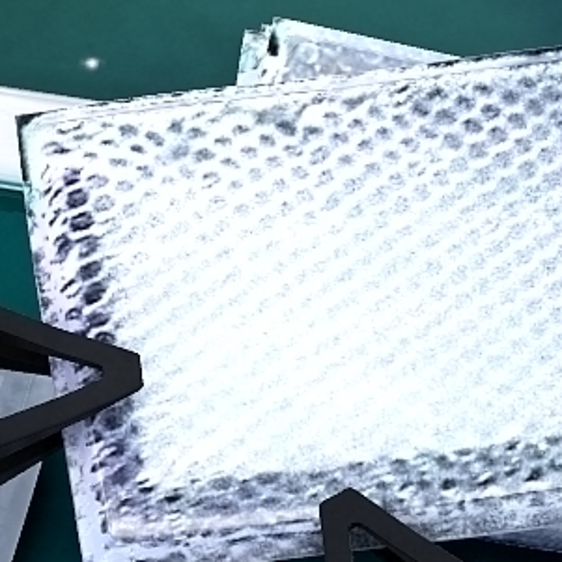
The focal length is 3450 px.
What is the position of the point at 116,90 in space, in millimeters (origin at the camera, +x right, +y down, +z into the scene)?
(-70, -81, 1475)

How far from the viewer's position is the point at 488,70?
4.379 ft

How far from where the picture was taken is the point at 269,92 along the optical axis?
1.34 meters

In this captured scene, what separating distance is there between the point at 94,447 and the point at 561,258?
19.1 cm

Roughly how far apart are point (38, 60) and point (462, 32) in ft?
0.60

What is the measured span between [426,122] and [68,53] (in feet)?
0.71

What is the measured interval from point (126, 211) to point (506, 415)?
166 mm

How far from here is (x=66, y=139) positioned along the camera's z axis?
4.361 ft

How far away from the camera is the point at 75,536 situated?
141.2 centimetres

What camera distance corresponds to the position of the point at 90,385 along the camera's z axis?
129.5 centimetres

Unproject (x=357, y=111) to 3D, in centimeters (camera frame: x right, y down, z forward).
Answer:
(2.9, -6.5, 132.9)

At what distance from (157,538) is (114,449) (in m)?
0.04

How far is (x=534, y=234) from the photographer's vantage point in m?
1.31

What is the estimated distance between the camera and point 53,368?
1.31 meters

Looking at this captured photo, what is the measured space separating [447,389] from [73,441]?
0.14 meters

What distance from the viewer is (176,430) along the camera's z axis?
129.4 centimetres

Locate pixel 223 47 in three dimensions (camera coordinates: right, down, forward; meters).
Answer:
(-0.025, -0.100, 1.482)

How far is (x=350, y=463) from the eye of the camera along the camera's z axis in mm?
1287
